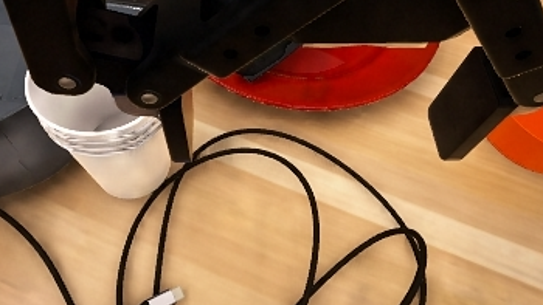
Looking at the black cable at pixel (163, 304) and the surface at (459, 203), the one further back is the surface at (459, 203).
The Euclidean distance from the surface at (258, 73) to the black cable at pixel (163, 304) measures 18.2 cm.
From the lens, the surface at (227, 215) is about 32.5 cm away.
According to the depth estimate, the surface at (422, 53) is 38.6 cm from the camera.
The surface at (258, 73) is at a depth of 35.5 cm.
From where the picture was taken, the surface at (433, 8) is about 9.1 cm away.
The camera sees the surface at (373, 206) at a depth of 34.0 cm.
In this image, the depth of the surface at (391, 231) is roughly 29.7 cm.
